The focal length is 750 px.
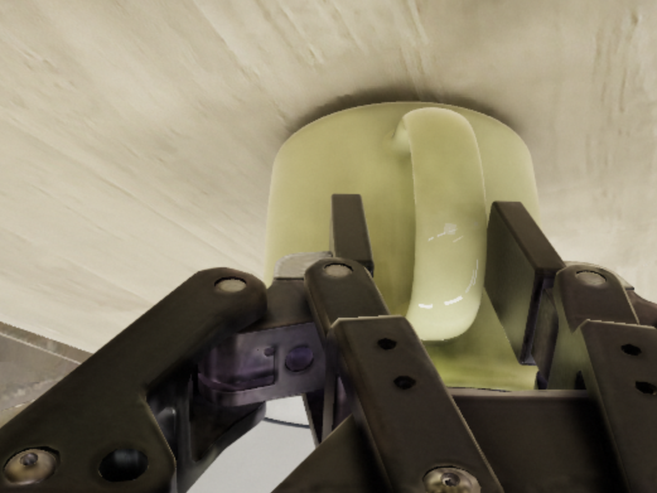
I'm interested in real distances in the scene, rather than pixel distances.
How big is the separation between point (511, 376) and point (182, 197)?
0.154 meters

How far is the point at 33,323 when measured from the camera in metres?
0.486

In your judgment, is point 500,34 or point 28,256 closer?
point 500,34

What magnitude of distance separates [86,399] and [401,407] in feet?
0.132

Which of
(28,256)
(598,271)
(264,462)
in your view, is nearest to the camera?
(598,271)

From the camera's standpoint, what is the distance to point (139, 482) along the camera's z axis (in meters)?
0.084

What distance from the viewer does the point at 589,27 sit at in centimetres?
18.6

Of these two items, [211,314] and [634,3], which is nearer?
[211,314]

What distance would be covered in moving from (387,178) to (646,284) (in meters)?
0.238

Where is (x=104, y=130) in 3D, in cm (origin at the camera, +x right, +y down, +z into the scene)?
(-7.3, -3.8, 24.1)

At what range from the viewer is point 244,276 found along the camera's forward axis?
128 mm

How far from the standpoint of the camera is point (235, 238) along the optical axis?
33.3 centimetres

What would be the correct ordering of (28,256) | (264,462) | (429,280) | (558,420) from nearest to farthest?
(558,420) → (429,280) → (28,256) → (264,462)

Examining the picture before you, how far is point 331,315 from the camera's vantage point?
0.386 ft

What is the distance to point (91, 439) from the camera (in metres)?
0.089

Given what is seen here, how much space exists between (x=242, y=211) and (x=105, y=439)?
0.710 ft

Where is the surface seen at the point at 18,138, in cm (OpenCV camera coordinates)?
(-10.3, -3.6, 24.6)

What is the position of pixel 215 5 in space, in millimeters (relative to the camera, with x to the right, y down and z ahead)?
(-28, -59, 180)

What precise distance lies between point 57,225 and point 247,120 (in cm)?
13.0

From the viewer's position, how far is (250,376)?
0.417 feet

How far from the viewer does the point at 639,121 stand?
0.754ft

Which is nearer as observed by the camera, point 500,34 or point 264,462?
point 500,34

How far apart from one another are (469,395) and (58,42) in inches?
5.82
